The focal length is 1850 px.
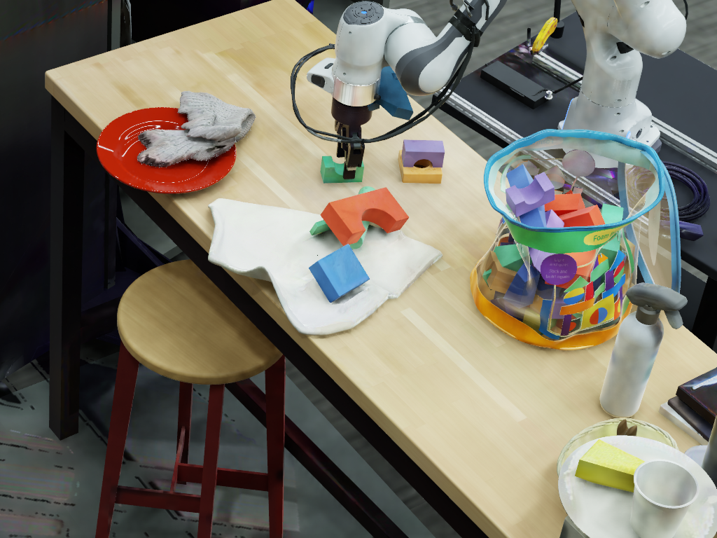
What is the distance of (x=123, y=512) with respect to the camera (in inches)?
161.58

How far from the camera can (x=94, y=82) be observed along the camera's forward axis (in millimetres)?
3614

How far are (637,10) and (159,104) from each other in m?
0.930

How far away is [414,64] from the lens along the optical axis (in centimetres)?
321.1

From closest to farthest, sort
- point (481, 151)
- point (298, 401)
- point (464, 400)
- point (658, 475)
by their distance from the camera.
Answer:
point (658, 475)
point (464, 400)
point (298, 401)
point (481, 151)

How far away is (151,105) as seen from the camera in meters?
3.578

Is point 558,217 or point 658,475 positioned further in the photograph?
point 558,217

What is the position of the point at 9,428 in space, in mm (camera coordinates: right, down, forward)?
(-803, 366, 4259)

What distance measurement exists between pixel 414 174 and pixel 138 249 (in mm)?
1258

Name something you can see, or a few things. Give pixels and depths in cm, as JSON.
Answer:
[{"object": "cup", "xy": [668, 496], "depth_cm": 268.9}, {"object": "grey cloth", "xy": [205, 115], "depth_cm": 348.5}]

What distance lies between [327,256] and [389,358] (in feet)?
0.697

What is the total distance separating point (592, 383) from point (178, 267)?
3.194 ft

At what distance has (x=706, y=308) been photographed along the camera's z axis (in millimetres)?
4048

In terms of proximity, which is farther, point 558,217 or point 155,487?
point 155,487

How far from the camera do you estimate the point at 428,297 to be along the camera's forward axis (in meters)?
3.247

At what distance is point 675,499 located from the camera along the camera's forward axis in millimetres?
2683

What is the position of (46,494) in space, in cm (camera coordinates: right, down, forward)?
(-69.4, 50.2, 411.9)

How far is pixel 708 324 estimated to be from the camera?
4.064 meters
